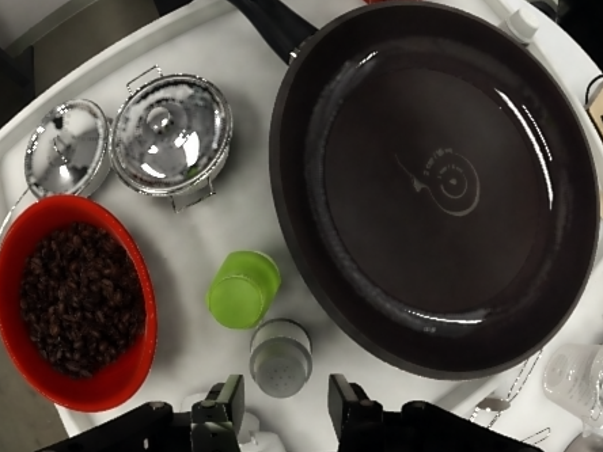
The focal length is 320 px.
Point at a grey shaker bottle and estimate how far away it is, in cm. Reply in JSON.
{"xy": [283, 369], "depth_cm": 16.4}
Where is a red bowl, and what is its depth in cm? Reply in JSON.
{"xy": [94, 391], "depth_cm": 18.6}
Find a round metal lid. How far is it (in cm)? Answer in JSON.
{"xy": [74, 166], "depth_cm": 22.4}
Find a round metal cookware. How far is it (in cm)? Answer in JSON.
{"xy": [197, 114], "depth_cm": 20.9}
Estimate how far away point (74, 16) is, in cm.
113.4
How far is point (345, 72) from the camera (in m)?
0.252
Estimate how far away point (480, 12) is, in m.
0.282
